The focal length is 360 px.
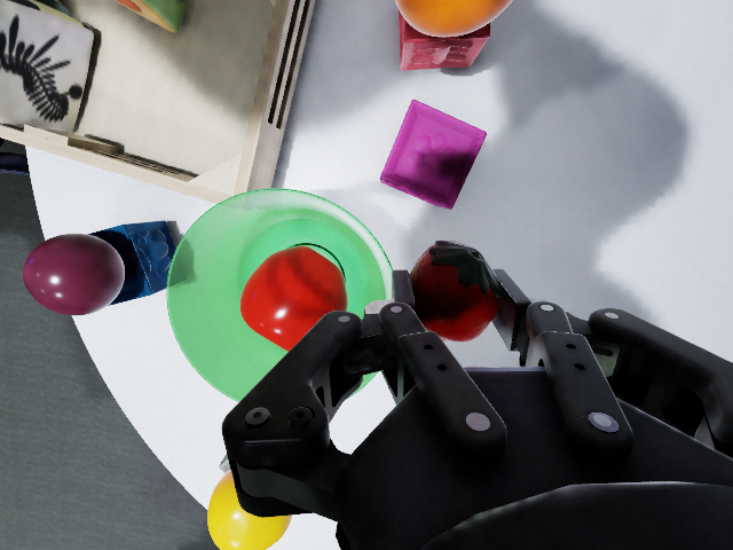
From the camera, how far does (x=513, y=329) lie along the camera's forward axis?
0.450ft

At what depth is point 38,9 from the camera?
23.2 cm

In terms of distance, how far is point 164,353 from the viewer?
0.335m

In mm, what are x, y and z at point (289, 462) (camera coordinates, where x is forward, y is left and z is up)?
(79, 17, -41)

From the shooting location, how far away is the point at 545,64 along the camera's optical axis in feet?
0.894

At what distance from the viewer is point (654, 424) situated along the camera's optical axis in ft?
0.264

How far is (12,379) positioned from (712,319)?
1.741 meters

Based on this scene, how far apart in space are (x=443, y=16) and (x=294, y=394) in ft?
0.624

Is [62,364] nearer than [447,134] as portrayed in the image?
No

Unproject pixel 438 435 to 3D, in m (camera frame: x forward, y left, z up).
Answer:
(0.079, -0.016, -0.035)

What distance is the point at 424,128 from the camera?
0.237 m

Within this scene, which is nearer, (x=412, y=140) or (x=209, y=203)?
(x=412, y=140)

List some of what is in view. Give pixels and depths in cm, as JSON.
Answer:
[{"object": "magenta cube", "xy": [439, 164], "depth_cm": 24.1}, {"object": "plum", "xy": [57, 262], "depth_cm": 21.5}]

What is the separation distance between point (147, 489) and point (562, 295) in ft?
5.000

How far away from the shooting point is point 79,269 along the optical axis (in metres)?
0.219

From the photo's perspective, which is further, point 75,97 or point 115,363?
point 115,363

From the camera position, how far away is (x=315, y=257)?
258 mm

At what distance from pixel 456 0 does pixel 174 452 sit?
1.401ft
